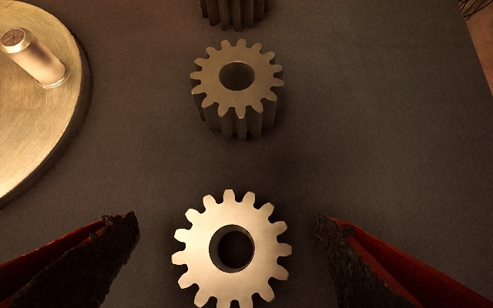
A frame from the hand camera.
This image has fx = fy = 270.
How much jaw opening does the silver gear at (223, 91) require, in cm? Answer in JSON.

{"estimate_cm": 4.0}

